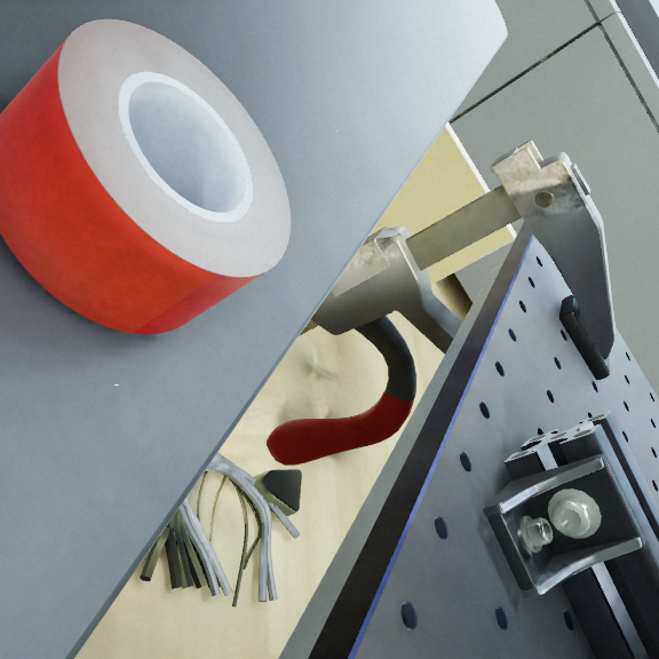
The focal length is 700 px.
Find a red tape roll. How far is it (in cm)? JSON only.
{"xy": [130, 132], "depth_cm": 11.3}
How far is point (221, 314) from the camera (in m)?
0.15
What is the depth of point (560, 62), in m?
1.81
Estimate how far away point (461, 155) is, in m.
1.40
